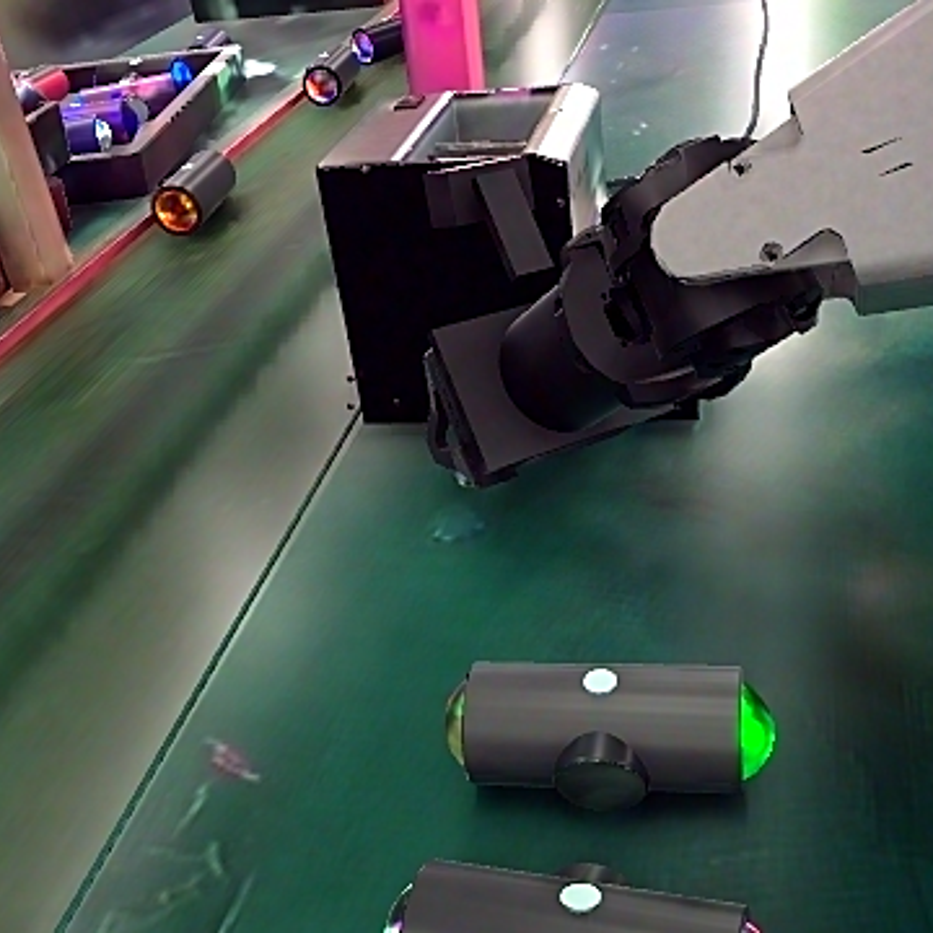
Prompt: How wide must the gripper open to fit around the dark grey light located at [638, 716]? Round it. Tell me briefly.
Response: My estimate is 0.05 metres.

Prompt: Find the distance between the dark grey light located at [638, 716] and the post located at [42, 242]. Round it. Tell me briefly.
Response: Estimated: 0.70 metres.

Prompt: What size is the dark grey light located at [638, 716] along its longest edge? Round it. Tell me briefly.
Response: It comes to about 0.11 metres.

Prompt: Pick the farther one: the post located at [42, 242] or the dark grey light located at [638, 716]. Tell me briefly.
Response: The post, it's more distant.

